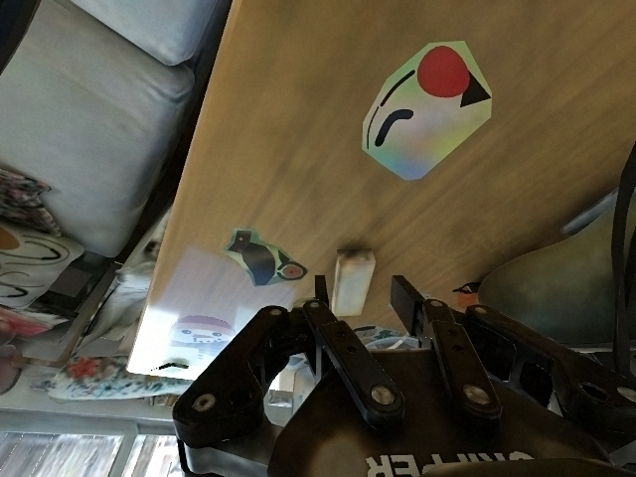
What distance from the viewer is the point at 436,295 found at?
0.23 metres

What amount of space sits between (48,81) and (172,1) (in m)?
0.33

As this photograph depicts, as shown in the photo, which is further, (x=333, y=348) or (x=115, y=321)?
(x=115, y=321)

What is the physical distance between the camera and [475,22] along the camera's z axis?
3.68 inches

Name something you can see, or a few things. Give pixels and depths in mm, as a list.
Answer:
- whitish block (348,289): 191 mm
- patterned cushion (29,214): 711 mm

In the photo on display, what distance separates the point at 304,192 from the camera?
144 millimetres

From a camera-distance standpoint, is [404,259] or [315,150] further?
[404,259]

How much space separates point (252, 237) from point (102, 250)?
102.9 cm

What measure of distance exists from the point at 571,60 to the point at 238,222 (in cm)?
18.2

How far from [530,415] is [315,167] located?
0.411 feet

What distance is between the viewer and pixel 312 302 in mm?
118

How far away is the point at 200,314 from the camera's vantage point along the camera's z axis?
0.24 m

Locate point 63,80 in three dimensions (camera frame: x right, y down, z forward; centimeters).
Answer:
(-54.3, -33.5, 51.2)

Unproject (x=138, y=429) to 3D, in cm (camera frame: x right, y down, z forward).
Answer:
(-91.6, 97.7, 122.8)

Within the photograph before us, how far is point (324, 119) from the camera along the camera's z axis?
116 mm

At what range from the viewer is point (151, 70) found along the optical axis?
0.51m

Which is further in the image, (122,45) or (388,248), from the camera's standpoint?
(122,45)

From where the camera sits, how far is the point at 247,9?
88 mm
